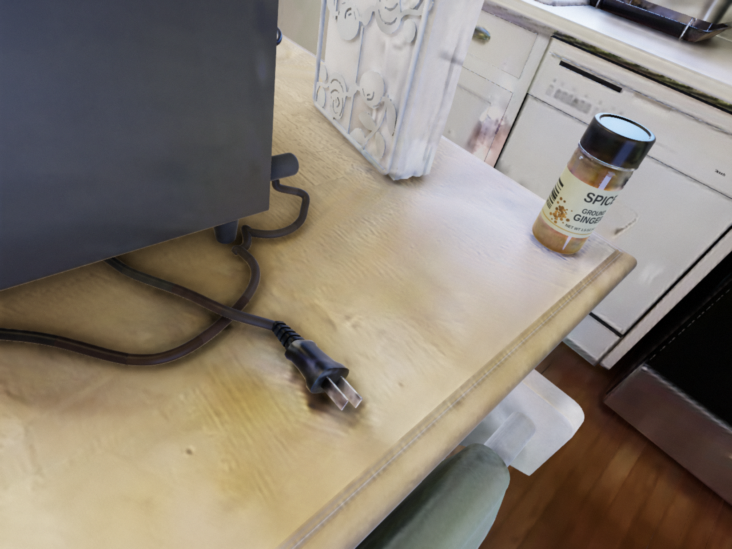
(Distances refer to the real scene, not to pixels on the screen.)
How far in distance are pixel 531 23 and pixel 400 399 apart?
4.226 ft

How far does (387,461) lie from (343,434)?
0.025m

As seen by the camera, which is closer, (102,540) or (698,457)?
(102,540)

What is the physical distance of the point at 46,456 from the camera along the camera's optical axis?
0.184 meters

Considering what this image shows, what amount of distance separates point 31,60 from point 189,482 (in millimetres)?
178

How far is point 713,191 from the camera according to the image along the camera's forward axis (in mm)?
1022

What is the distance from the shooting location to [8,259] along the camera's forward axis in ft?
0.664

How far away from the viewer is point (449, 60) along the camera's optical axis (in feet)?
1.086

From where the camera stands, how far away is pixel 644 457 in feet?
4.288

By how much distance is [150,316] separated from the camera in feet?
0.797

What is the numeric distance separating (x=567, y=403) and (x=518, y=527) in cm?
95.8

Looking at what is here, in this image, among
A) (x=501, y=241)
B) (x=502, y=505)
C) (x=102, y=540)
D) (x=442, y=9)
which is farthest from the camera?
(x=502, y=505)

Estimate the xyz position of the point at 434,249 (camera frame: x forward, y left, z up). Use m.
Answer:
(0.335, -0.053, 0.019)

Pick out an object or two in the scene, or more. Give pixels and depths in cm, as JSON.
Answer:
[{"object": "spice jar", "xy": [571, 220], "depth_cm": 33.8}, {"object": "black power cord", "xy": [308, 360], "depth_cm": 21.9}]

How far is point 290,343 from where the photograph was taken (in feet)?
0.759

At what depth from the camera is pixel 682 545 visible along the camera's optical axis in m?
1.139

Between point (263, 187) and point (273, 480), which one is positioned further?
point (263, 187)

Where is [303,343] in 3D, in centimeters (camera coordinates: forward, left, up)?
(22.7, 3.3, -3.6)
